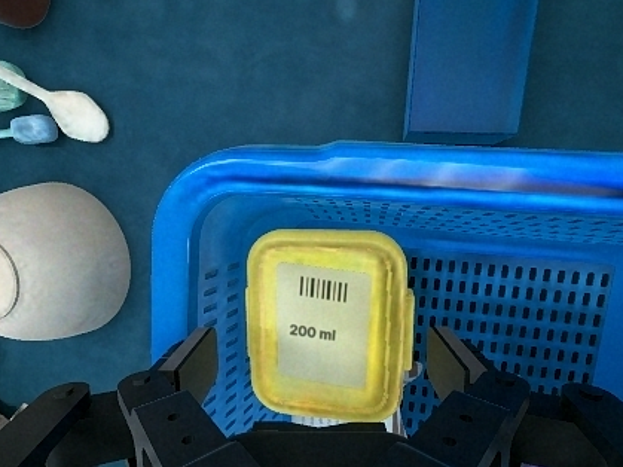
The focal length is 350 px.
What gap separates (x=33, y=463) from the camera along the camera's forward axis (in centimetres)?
7.2

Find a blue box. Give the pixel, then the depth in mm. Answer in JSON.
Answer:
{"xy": [451, 94], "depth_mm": 171}

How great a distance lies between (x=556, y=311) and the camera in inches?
8.29

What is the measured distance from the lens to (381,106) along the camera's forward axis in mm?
215

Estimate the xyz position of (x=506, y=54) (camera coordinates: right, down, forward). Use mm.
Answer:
(89, -82, 165)

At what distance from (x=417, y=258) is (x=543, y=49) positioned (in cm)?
13.3

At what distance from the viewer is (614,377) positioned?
20.2cm

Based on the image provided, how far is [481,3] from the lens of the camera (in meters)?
0.164

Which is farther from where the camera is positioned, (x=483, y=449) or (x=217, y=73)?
(x=217, y=73)

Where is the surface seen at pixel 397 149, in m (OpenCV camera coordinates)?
(0.029, -0.029, 0.122)

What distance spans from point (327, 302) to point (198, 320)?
2.26 inches

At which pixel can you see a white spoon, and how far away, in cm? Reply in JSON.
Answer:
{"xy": [78, 119], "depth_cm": 25.1}

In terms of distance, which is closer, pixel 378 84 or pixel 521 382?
pixel 521 382

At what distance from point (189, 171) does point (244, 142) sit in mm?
104

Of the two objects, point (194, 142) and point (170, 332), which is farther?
point (194, 142)

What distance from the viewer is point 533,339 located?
211mm

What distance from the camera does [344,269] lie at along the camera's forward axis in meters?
0.157

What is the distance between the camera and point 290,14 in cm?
21.8

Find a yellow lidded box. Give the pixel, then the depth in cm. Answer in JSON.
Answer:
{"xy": [312, 356], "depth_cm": 16.4}

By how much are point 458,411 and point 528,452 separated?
34 mm
